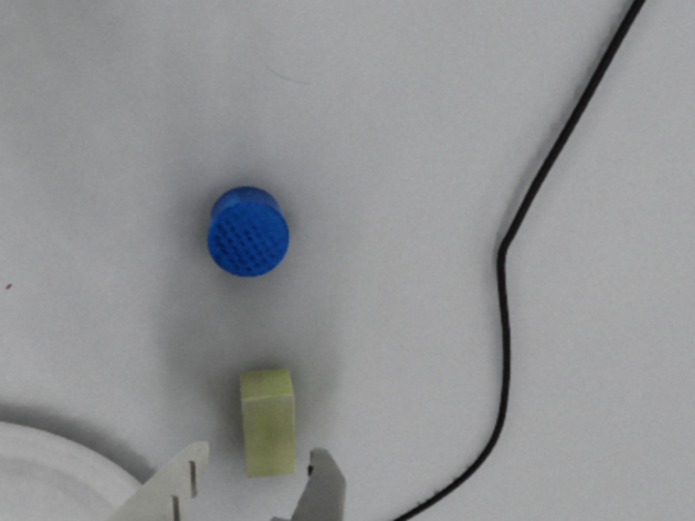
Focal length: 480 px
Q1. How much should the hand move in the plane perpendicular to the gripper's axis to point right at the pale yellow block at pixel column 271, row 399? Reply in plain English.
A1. 0.009 m to the right and 0.017 m up to line up with the pale yellow block at pixel column 271, row 399.

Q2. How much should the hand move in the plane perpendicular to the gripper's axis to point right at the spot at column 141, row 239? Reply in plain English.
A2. 0.038 m to the left and 0.078 m up to line up with the spot at column 141, row 239.

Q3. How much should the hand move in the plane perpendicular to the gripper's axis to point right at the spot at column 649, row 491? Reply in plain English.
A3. 0.206 m to the right and 0.062 m down to line up with the spot at column 649, row 491.

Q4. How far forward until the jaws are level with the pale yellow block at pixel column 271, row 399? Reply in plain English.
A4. It's 0.006 m.

